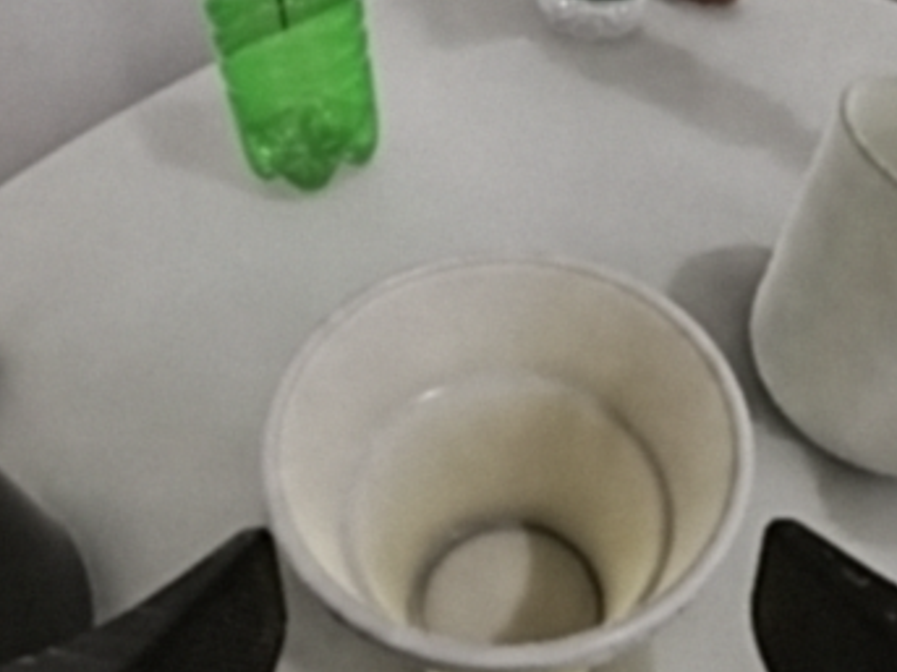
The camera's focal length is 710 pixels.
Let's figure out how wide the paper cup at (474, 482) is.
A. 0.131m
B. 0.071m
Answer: B
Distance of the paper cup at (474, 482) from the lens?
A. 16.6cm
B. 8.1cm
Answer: A
